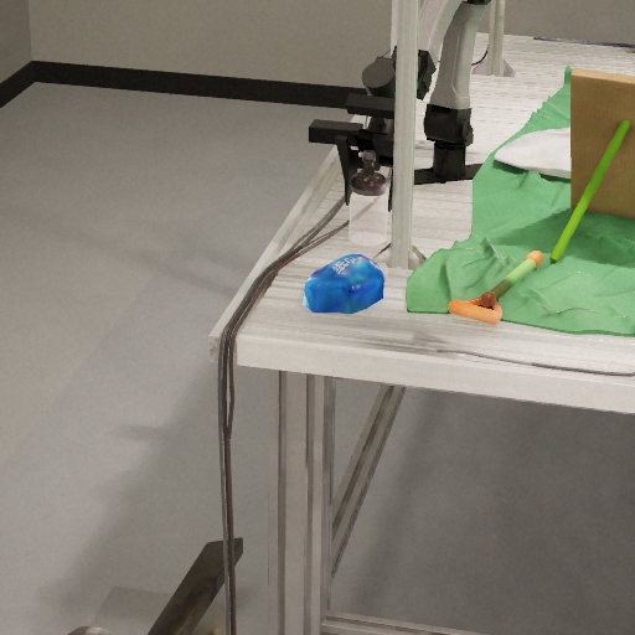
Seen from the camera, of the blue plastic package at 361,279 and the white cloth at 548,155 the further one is the white cloth.
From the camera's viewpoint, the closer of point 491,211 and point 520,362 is point 520,362.
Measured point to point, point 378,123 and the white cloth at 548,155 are 0.49 m apart.
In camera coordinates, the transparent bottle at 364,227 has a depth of 2.73 m.
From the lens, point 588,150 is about 2.77 m away.
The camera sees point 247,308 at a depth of 2.50 m.
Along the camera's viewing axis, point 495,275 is 2.59 m out.
